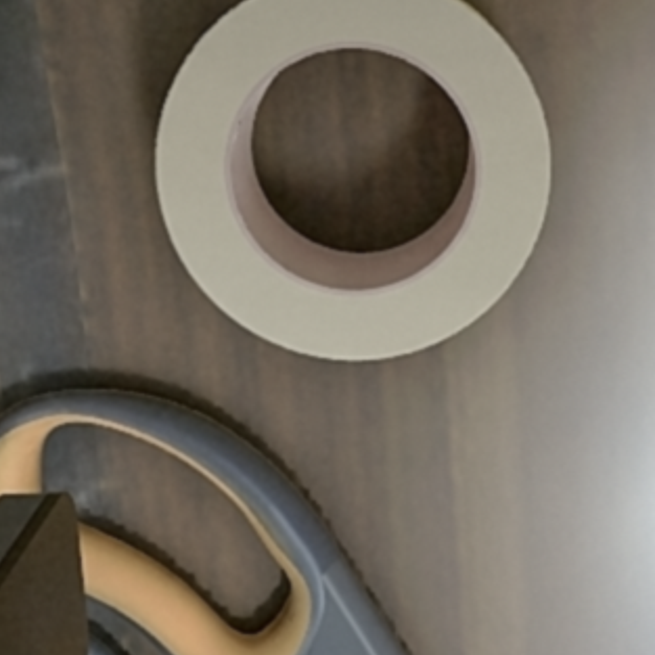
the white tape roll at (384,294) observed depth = 8.8 in
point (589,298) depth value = 9.8 in
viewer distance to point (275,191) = 9.8 in
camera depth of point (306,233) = 9.8 in
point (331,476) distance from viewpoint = 10.3 in
